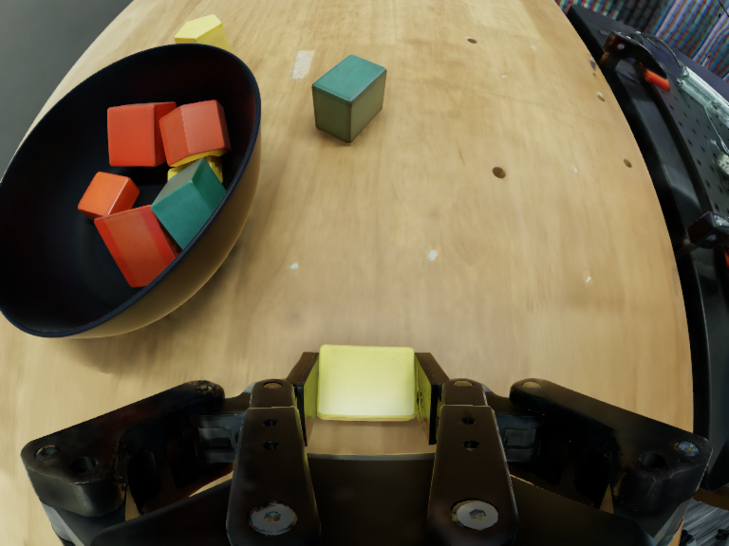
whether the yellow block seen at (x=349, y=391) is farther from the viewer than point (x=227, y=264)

No.

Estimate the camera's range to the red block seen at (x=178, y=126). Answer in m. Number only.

0.150

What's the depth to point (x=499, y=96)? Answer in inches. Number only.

9.0

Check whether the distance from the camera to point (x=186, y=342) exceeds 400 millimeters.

No.

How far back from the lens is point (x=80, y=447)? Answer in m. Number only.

0.044

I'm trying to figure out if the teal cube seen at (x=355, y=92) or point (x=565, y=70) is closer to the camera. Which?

teal cube seen at (x=355, y=92)

